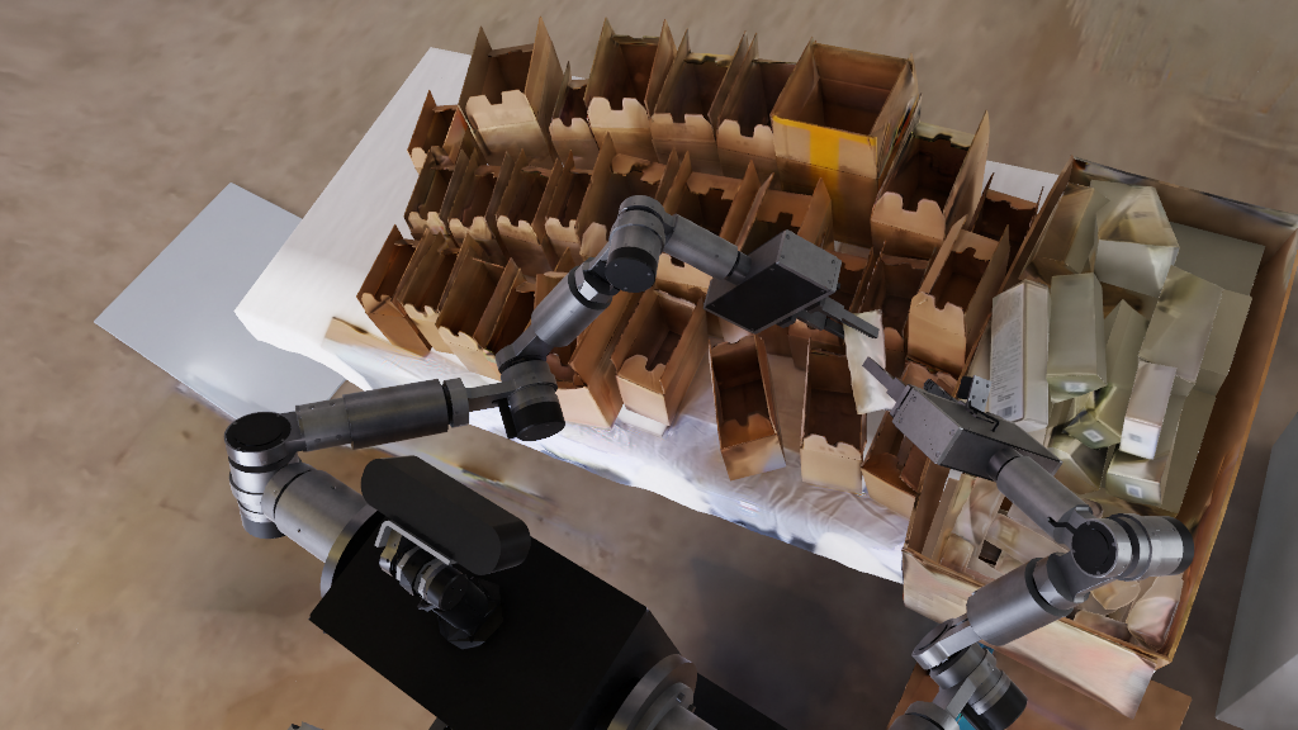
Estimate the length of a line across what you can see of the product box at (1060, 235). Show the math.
Real span ~ 7.6 cm
Endpoints: (1044, 227), (1090, 250)
Apparent span = sqrt((1090 - 1044)**2 + (250 - 227)**2) = 51 px
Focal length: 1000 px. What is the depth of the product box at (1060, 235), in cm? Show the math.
Depth = focal length * real span / apparent span = 1000 * 7.6 / 51 = 149.0 cm
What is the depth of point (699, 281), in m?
1.646
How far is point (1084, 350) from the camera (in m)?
1.337
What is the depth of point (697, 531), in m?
2.276
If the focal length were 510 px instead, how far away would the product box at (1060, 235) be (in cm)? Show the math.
Depth = focal length * real span / apparent span = 510 * 7.6 / 51 = 76.0 cm
